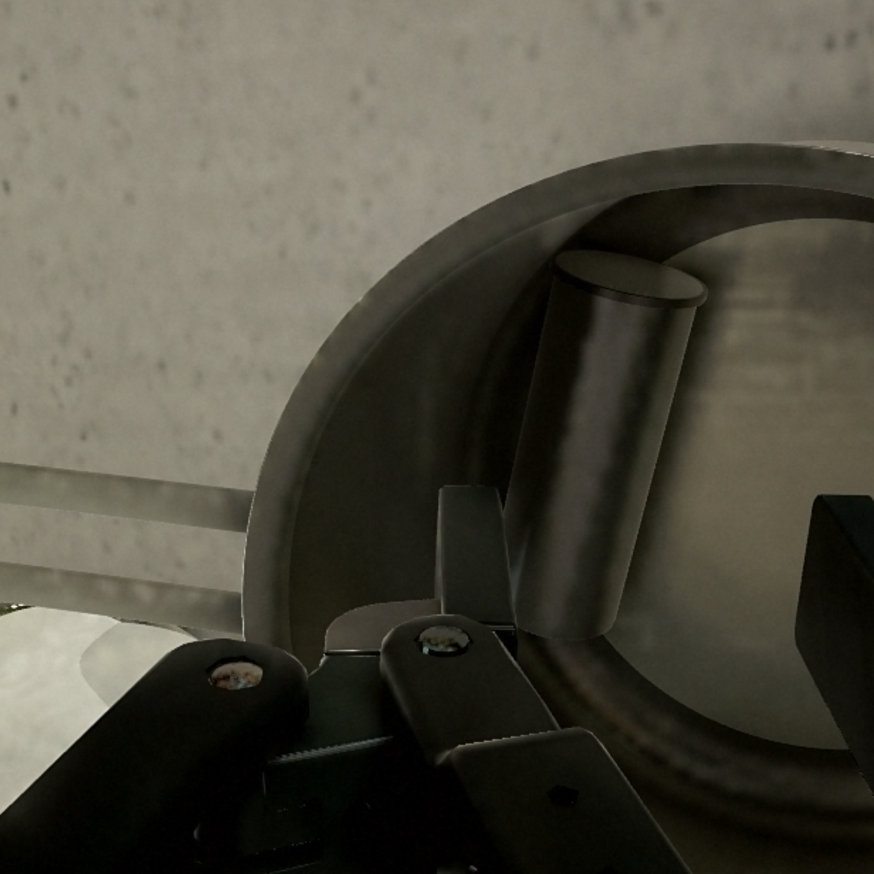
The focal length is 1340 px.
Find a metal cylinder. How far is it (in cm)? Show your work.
Position in the image: (592, 416)
Edges: (539, 635), (634, 255)
Apparent size = sqrt((634 - 539)^2 + (635 - 255)^2) = 392 px
Real size ≈ 8.6 cm
Depth = focal length * real size / apparent size = 1340 * 8.6 / 392 = 29.4 cm
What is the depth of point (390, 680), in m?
0.118
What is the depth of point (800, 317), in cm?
28.7
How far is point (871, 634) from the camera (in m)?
0.144
